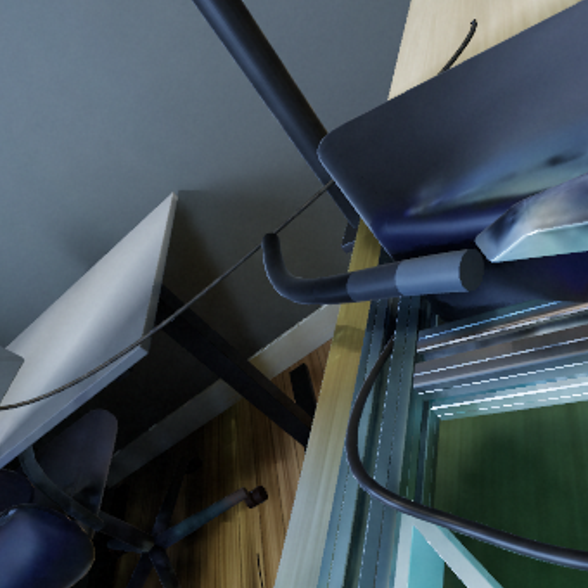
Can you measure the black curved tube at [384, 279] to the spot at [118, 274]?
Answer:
100.8 cm
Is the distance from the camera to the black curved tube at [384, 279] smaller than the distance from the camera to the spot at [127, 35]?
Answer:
yes
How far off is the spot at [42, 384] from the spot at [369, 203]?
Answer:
88.8 cm
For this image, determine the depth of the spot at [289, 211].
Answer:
144.2 cm
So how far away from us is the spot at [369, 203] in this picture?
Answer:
27.4 cm
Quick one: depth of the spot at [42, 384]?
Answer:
90.7 cm
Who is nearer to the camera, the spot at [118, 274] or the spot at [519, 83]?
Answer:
the spot at [519, 83]
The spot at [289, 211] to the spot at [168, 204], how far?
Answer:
36.5 cm
